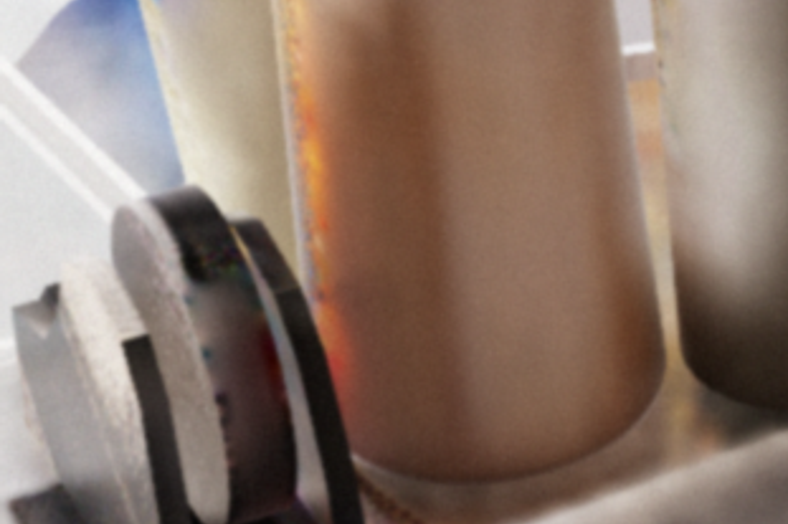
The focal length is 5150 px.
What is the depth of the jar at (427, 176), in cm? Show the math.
True size ≈ 8.4 cm
Edge pixels: (291, 196), (635, 147)
Size in the image = sqrt((635 - 291)^2 + (196 - 147)^2) = 347 px
Depth = focal length * true size / size in the image = 5150 * 8.4 / 347 = 124.7 cm
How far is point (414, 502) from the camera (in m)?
1.258
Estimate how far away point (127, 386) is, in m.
1.182
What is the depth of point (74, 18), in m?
1.484
